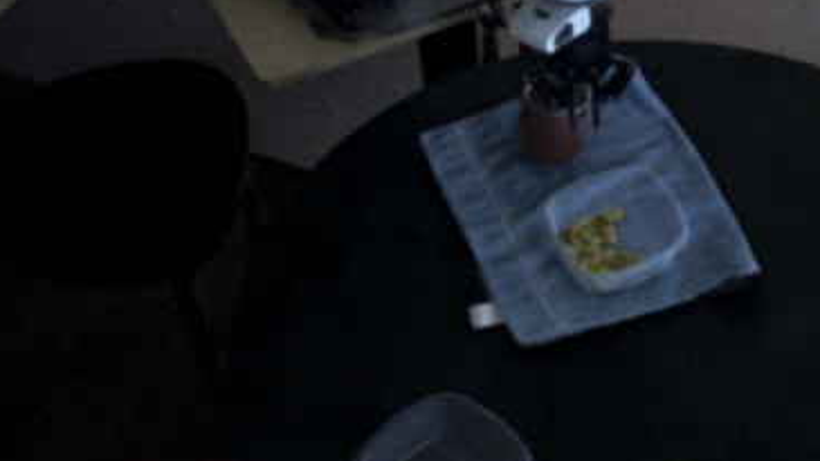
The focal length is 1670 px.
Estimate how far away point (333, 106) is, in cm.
345.8
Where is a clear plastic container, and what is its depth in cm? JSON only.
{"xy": [661, 214], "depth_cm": 213.7}
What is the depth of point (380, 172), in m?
2.264
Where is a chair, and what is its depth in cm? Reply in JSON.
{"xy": [149, 201], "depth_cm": 265.1}
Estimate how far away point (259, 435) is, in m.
1.989
